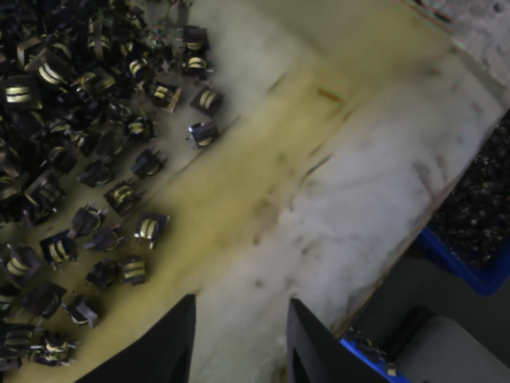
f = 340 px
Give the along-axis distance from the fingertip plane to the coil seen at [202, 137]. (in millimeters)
Approximately 94mm.

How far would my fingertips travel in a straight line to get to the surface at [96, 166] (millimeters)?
Approximately 119mm.

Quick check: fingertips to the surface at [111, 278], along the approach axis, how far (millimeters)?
Approximately 55mm.

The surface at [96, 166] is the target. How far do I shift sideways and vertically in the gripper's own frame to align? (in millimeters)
Left by 80mm / up by 23mm.

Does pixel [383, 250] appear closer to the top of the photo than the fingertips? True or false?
True.

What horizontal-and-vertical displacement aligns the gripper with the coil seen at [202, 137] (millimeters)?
Left by 24mm / up by 36mm.

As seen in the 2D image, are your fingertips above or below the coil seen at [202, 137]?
Below.

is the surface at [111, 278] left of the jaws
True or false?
True.

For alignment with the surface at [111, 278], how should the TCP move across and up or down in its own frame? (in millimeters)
Left by 69mm / down by 28mm.

